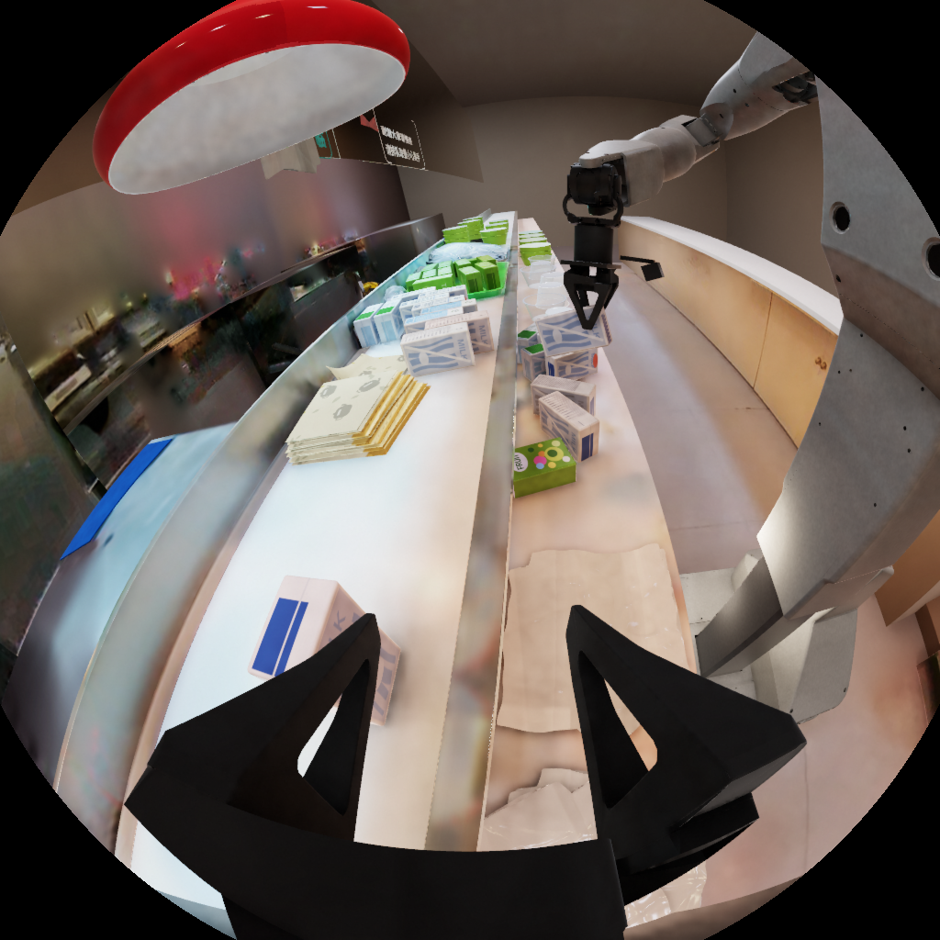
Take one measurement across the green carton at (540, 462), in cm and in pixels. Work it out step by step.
Real size ≈ 7.2 cm
Edge pixels: (535, 443), (547, 490)
Apparent size = √((547 − 535)² + (490 − 443)²) = 49 px
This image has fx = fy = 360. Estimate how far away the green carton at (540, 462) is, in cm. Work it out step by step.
Depth = focal length × real size / apparent size = 360 × 7.2 / 49 = 52.9 cm
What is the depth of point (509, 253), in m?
1.265
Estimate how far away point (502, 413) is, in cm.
44.0
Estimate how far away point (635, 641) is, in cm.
31.3
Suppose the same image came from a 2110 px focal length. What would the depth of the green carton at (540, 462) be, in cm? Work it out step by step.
Depth = focal length × real size / apparent size = 2110 × 7.2 / 49 = 310.0 cm
